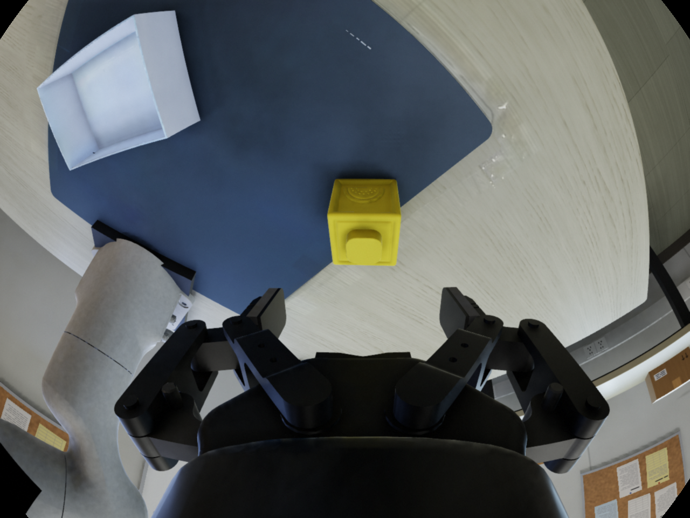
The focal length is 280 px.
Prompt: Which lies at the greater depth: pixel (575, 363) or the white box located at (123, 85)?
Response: Of pixel (575, 363) and the white box located at (123, 85), the more remote from the camera is the white box located at (123, 85).

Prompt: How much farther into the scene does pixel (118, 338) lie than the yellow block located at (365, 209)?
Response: The distance from the camera to pixel (118, 338) exceeds that to the yellow block located at (365, 209) by 0.041 m.

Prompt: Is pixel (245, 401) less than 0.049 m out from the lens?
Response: No.

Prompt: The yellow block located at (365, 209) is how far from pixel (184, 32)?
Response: The direct distance between pixel (184, 32) and the yellow block located at (365, 209) works out to 0.199 m.

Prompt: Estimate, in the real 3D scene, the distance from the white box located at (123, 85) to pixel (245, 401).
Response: Taking depth into account, the white box located at (123, 85) and pixel (245, 401) are 0.272 m apart.

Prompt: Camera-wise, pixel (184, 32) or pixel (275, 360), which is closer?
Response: Measured from the camera, the closer of pixel (184, 32) and pixel (275, 360) is pixel (275, 360).

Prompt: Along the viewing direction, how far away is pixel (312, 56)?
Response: The z-distance from the camera to pixel (312, 56) is 0.158 m.

